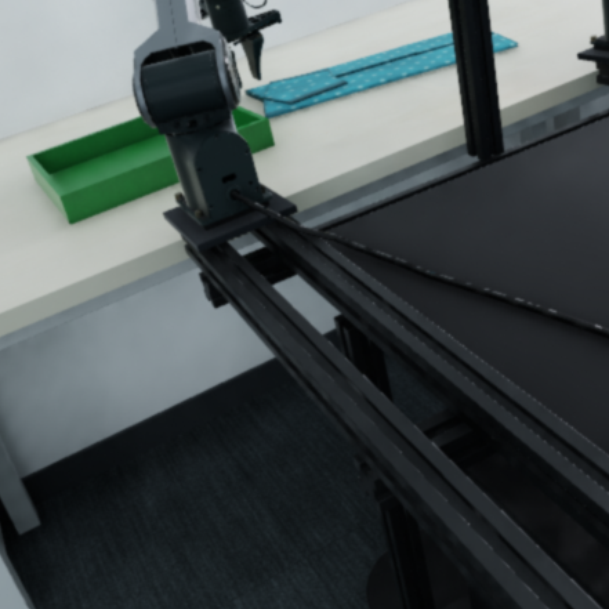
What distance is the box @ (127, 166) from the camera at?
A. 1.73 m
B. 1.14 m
B

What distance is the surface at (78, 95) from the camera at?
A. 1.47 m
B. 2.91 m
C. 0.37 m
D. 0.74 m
A

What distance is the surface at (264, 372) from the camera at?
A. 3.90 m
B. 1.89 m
B

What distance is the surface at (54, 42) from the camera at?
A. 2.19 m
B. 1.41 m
B

